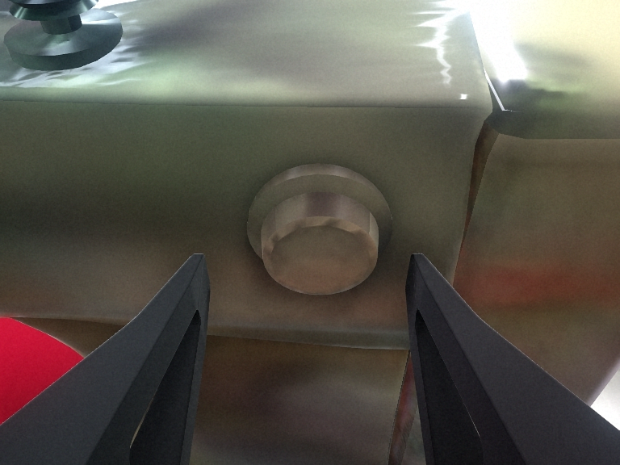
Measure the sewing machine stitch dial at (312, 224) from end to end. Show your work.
Actual size ≈ 3.6 cm
Endpoints: (257, 193), (376, 261)
Size in the image = √((376 - 257)² + (261 - 193)²) = 137 px
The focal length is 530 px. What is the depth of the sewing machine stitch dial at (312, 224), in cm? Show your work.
Depth = focal length × actual size / size in the image = 530 × 3.6 / 137 = 13.9 cm
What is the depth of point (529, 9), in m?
0.17
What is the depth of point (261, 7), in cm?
15.1
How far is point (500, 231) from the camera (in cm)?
14.2
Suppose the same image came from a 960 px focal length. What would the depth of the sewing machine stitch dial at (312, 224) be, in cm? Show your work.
Depth = focal length × actual size / size in the image = 960 × 3.6 / 137 = 25.2 cm
